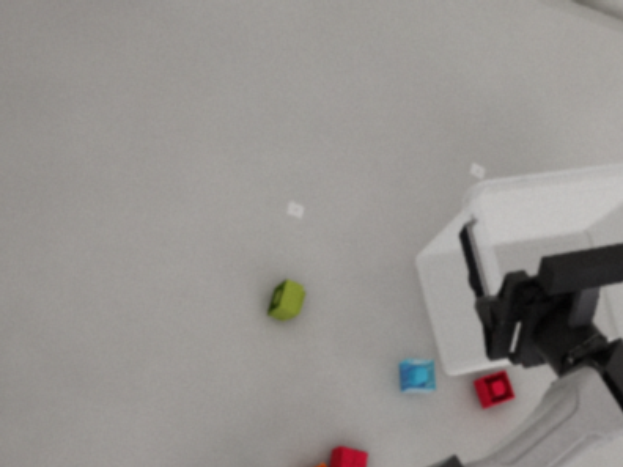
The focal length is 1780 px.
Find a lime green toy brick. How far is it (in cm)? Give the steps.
Position in the image: (288, 304)
Opposite edges: (280, 320), (293, 281)
Size in pixels = sqrt((293 - 280)**2 + (320 - 281)**2) = 41 px
Physical size ~ 4.3 cm
Distance = focal length * physical size / size in pixels = 1780 * 4.3 / 41 = 186.7 cm
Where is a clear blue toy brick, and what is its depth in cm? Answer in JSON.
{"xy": [414, 376], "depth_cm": 184.9}
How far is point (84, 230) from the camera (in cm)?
173.4
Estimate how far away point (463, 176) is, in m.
1.975
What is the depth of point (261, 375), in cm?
178.7
